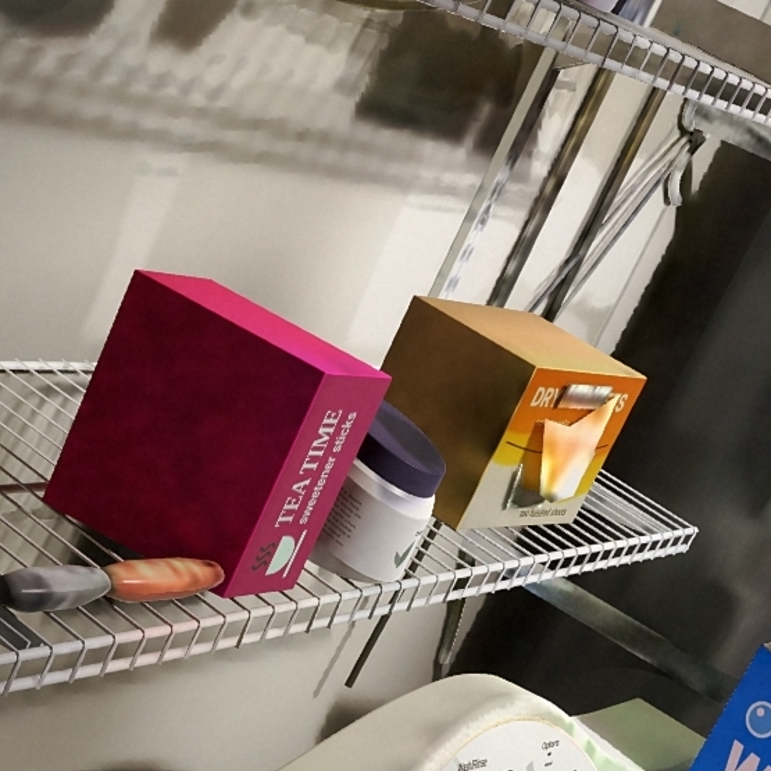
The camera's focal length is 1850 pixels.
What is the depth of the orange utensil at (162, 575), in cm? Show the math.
Real span ~ 2.3 cm
Endpoints: (161, 558), (164, 600)
Span in the image = sqrt((164 - 161)**2 + (600 - 558)**2) = 42 px
Depth = focal length * real span / span in the image = 1850 * 2.3 / 42 = 101.3 cm
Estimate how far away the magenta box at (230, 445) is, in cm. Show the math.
Real span ~ 16.2 cm
Endpoints: (90, 379), (337, 495)
Span in the image = sqrt((337 - 90)**2 + (495 - 379)**2) = 273 px
Depth = focal length * real span / span in the image = 1850 * 16.2 / 273 = 109.8 cm
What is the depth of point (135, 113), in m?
1.28
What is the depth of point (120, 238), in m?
1.35
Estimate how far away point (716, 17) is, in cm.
134.7
